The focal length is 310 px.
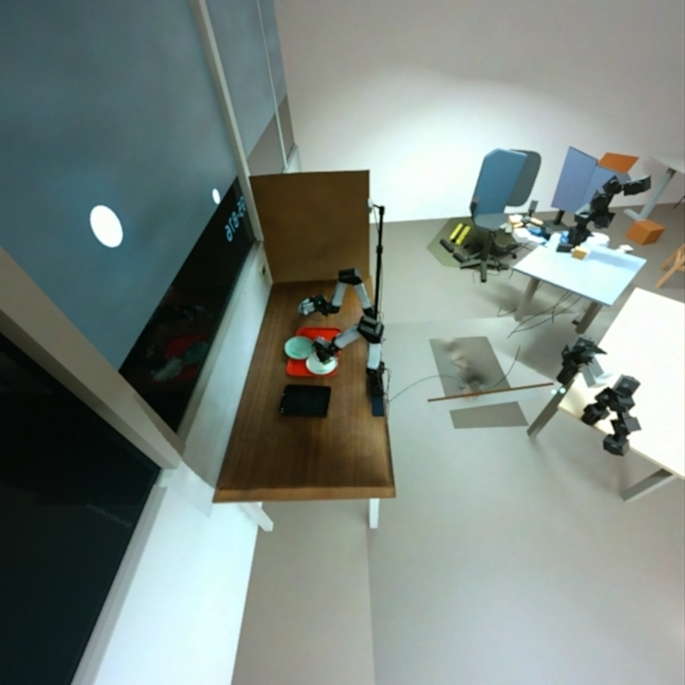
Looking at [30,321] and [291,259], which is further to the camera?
[291,259]

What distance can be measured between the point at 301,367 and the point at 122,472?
41.71 inches

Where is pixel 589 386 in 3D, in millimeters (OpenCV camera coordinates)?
(1175, 210, 1483)

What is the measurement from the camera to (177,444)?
112.6cm

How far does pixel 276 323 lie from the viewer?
85.78 inches

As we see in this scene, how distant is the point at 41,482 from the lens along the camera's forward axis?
2.271ft

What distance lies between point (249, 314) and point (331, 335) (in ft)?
1.765

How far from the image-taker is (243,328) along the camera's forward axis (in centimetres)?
184.1

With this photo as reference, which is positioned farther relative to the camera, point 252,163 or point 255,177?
point 252,163

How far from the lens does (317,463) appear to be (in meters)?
1.468

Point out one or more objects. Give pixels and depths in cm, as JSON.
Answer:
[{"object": "black tray", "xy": [298, 402], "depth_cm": 169.7}]

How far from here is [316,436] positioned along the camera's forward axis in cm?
156.3

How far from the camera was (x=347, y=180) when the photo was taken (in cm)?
195.2

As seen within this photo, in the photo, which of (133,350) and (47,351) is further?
(133,350)

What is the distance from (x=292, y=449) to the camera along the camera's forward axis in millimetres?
1522

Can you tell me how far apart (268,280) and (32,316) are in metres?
1.816

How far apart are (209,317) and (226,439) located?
615 mm

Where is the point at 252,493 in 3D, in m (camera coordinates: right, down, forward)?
(-0.401, 0.676, 1.391)
